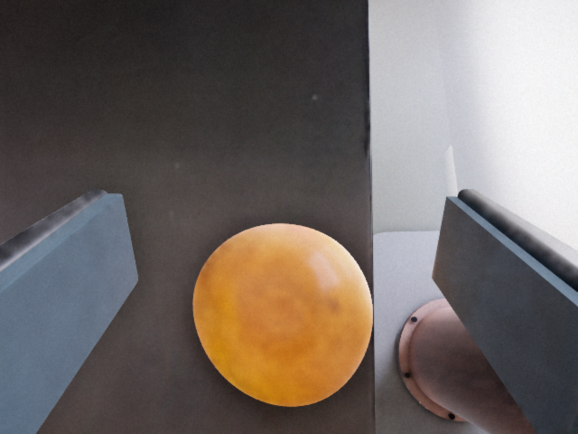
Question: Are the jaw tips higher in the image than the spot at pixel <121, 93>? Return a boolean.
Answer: false

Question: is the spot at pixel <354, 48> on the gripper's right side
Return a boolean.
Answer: true

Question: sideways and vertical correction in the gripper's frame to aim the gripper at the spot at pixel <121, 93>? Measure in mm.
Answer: left by 58 mm; up by 26 mm

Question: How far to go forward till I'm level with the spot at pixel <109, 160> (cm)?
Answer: 4.9 cm

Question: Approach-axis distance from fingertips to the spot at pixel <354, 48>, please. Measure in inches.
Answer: 3.0 in

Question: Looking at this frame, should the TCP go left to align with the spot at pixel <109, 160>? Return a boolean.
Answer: true

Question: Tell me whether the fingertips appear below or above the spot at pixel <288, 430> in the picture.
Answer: above

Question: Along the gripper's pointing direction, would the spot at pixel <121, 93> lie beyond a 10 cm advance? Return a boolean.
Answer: false

